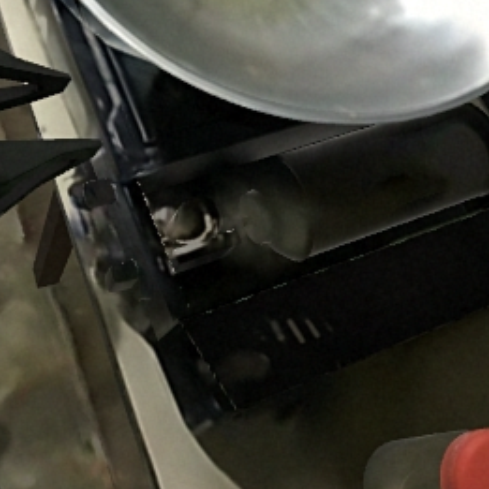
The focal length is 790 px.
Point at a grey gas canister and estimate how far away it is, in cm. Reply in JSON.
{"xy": [319, 214], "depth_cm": 46.3}
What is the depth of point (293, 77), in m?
0.454
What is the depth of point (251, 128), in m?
0.493
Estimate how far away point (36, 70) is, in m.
0.393
